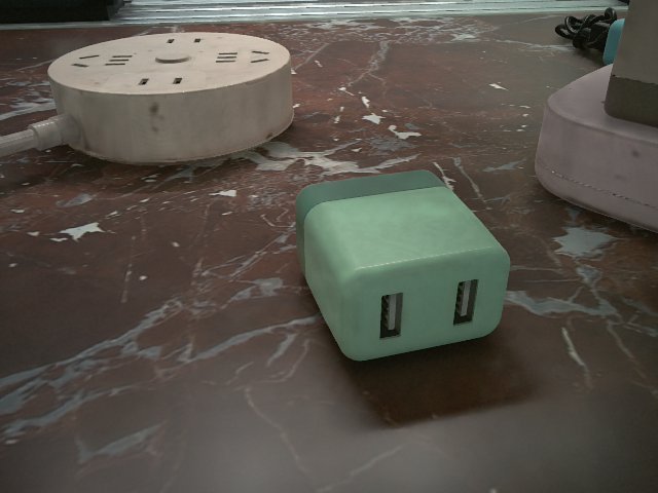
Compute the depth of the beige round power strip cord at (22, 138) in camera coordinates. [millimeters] 219 millimeters
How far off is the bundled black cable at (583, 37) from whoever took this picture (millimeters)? 371 millimeters
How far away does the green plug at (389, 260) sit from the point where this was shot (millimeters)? 129 millimeters
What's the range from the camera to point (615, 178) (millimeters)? 186 millimeters
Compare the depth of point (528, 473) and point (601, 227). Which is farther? point (601, 227)
